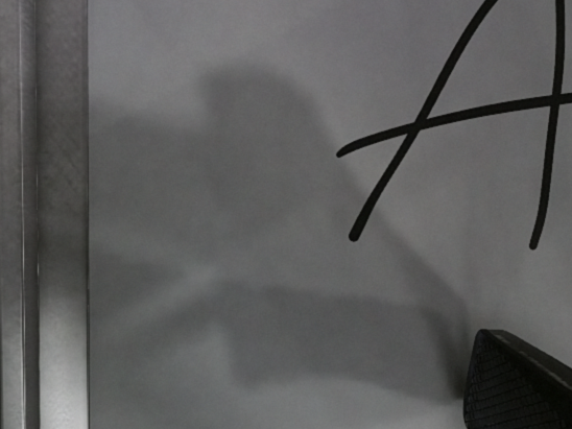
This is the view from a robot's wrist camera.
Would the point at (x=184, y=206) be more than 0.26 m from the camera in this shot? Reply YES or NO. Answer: NO
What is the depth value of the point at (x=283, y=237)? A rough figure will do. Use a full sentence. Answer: The estimated depth of the point at (x=283, y=237) from the camera is 0.12 m.
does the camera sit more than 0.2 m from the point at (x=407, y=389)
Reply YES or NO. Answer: NO
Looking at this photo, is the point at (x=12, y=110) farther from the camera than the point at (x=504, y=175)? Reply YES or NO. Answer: NO
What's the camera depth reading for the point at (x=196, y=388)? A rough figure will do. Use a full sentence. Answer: Measured from the camera, the point at (x=196, y=388) is 0.11 m away.
